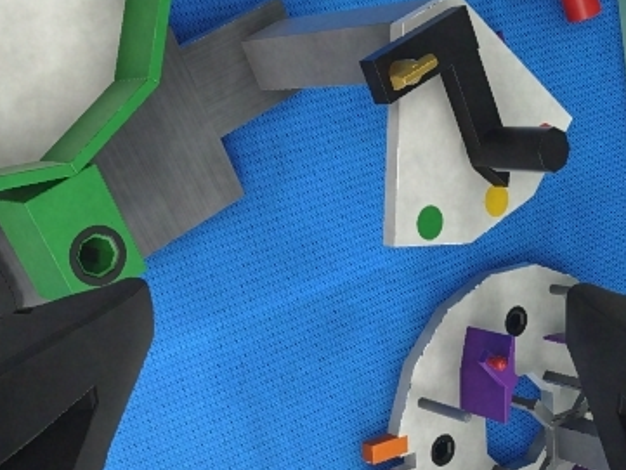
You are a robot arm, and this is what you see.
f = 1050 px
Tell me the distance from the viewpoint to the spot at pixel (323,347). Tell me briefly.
44.0 cm or so.
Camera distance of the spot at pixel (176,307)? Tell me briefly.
Close to 39.8 cm.
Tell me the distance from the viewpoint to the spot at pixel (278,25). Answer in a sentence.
I'd say 39.5 cm.
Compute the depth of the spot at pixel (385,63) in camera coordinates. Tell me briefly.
30.4 cm, roughly.
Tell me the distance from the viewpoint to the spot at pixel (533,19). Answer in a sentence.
Its depth is about 49.5 cm.
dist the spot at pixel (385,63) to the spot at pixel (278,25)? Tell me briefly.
Just about 10.2 cm.
